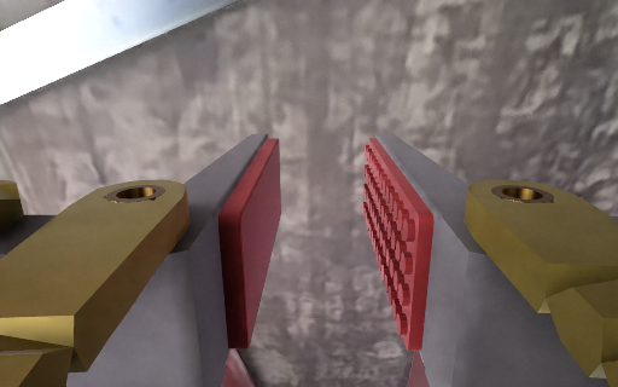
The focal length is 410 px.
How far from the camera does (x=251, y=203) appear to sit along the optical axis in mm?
62

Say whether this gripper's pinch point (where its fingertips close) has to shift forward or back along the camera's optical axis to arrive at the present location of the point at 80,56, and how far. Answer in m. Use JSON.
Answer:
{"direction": "forward", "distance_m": 0.064}

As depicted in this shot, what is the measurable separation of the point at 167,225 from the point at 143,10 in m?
0.15

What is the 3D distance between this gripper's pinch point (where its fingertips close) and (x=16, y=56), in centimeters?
15.3

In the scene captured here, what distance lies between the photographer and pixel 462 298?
42 mm

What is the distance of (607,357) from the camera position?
23 millimetres

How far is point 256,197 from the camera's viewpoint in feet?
0.22

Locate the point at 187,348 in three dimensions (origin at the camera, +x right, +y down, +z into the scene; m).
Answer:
(-0.013, 0.017, 0.044)

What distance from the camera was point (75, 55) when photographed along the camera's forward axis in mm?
171

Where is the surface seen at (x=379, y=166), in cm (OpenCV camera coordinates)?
(1.5, -0.6, 8.4)

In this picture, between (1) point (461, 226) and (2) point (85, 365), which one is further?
(1) point (461, 226)

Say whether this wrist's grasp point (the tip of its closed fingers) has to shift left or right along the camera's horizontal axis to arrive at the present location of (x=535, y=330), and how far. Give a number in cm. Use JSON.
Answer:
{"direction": "right", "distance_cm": 2.0}

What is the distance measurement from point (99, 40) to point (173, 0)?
0.04m

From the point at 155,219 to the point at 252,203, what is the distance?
2.7cm

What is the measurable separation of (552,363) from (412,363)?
0.24 metres

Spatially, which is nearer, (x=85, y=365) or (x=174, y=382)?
(x=85, y=365)

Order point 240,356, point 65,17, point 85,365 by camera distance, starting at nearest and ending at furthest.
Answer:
1. point 85,365
2. point 65,17
3. point 240,356

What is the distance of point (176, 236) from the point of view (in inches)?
1.62

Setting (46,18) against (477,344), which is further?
(46,18)

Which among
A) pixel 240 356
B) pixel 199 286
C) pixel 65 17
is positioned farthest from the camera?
pixel 240 356

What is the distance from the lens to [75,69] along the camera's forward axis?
0.571ft

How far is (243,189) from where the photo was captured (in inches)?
2.52

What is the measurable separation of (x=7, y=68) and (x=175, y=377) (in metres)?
0.19

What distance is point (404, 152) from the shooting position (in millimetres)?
84

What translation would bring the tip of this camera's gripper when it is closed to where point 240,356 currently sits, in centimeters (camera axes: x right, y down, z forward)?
(-4.7, 10.7, 15.2)

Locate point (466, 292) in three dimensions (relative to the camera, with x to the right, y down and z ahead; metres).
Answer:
(0.016, 0.010, 0.042)
